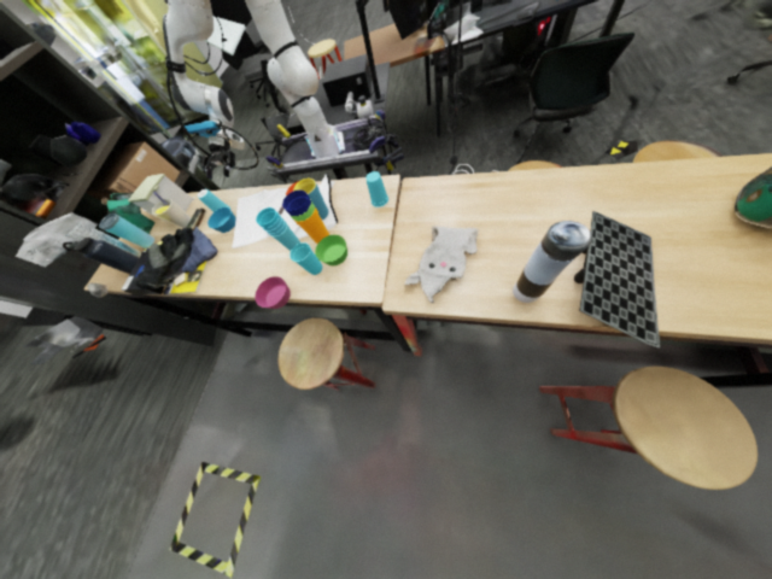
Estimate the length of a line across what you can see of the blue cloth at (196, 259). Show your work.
True span ≈ 16.4 cm
Edge pixels: (186, 272), (211, 241)
Apparent span = sqrt((211 - 186)^2 + (272 - 241)^2) = 40 px
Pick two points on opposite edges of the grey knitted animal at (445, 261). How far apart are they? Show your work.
True span ≈ 14.3 cm
Edge pixels: (424, 251), (464, 270)
Apparent span = sqrt((464 - 424)^2 + (270 - 251)^2) = 44 px
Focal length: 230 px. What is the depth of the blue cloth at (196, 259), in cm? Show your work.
Distance = focal length * true span / apparent span = 230 * 16.4 / 40 = 94.3 cm
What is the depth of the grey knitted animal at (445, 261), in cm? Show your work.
Distance = focal length * true span / apparent span = 230 * 14.3 / 44 = 74.8 cm
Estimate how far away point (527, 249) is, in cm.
73.0
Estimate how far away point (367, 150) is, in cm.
113.9
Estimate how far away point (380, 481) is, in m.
1.378
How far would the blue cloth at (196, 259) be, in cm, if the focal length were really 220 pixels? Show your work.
Distance = focal length * true span / apparent span = 220 * 16.4 / 40 = 90.2 cm
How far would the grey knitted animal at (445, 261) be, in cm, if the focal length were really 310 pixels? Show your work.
Distance = focal length * true span / apparent span = 310 * 14.3 / 44 = 100.8 cm
